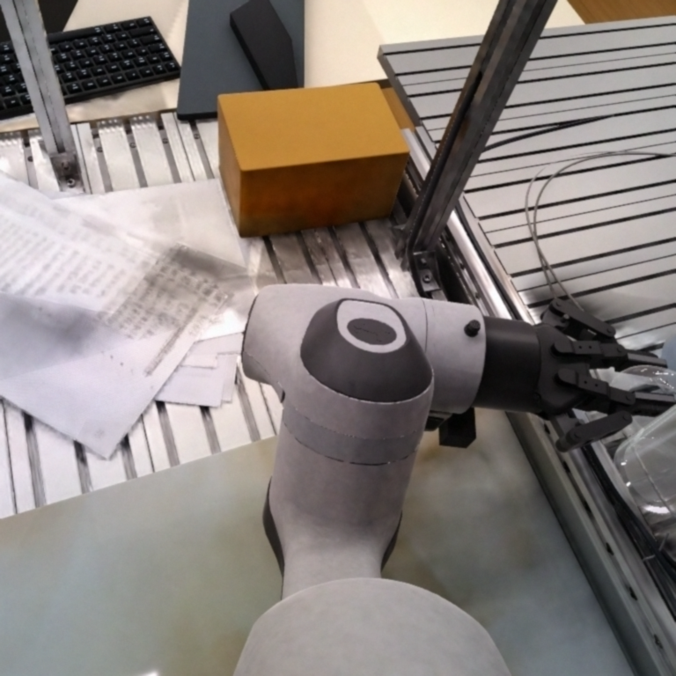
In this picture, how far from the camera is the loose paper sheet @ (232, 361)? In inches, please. 26.4 inches
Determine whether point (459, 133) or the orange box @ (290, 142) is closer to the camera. point (459, 133)
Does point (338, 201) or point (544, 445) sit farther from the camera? point (338, 201)
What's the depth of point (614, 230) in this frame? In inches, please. 29.5 inches
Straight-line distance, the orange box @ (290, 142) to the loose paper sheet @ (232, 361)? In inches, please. 9.4 inches
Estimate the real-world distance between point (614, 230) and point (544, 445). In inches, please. 11.2 inches
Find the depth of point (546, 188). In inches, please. 30.2 inches
